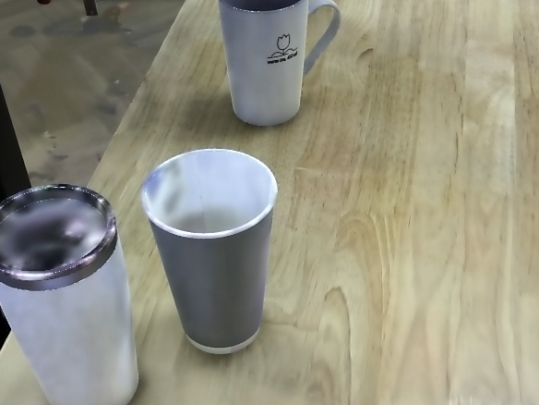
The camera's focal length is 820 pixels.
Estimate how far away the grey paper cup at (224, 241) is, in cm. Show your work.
Actual size ≈ 14.6 cm
Endpoints: (194, 150), (256, 336)
Size in pixels = √((256 − 194)² + (336 − 150)²) = 196 px
Depth = focal length × actual size ÷ size in pixels = 820 × 14.6 ÷ 196 = 61.1 cm
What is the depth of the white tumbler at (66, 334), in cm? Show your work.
Actual size ≈ 7.4 cm
Endpoints: (20, 347), (131, 317)
Size in pixels = √((131 − 20)² + (347 − 317)²) = 115 px
Depth = focal length × actual size ÷ size in pixels = 820 × 7.4 ÷ 115 = 52.8 cm
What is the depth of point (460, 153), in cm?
78.5
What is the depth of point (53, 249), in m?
0.494
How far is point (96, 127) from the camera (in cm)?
200.4
